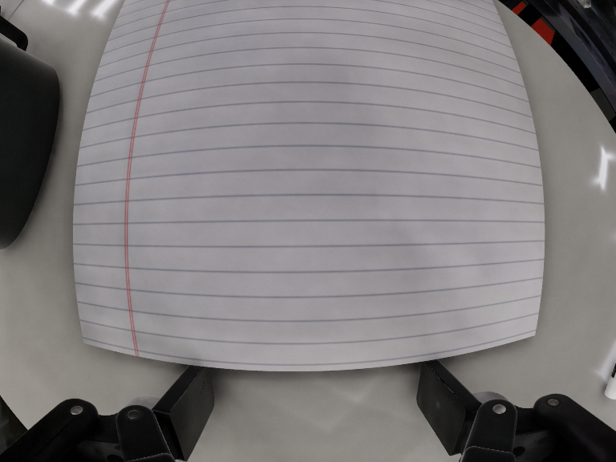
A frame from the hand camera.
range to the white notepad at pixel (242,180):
9.1 centimeters
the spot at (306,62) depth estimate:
9.2 centimeters
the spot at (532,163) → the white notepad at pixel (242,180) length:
12.7 centimeters
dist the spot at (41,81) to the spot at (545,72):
28.5 centimeters
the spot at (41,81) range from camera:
7.8 centimeters
